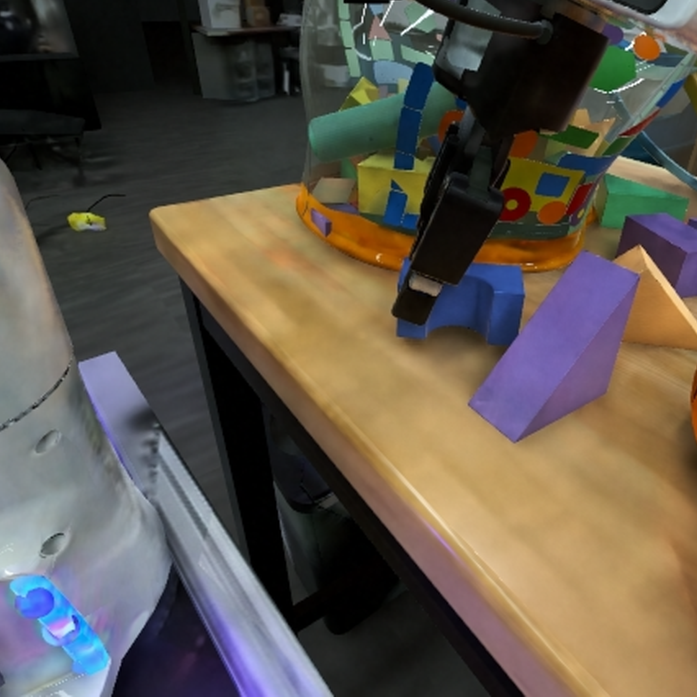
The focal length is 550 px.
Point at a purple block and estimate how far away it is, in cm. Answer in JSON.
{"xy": [540, 385], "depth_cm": 27.5}
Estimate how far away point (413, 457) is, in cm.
26.3
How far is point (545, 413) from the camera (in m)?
0.276
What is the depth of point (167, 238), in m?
0.487
